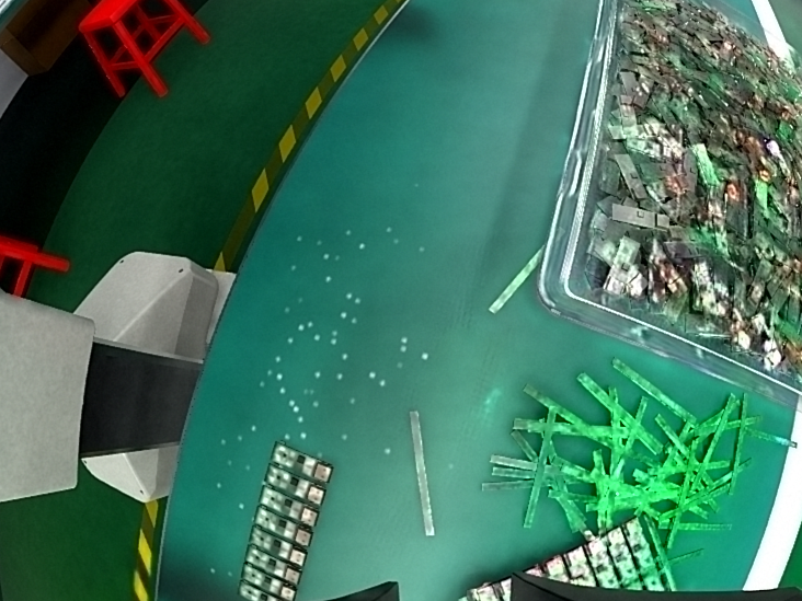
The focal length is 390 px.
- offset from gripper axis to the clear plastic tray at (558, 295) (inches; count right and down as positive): +1.8, -3.8
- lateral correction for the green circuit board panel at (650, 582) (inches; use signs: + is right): +4.1
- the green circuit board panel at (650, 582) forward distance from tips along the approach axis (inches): 3.1
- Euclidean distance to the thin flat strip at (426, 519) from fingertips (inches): 3.6
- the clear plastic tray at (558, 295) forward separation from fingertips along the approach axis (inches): 2.7
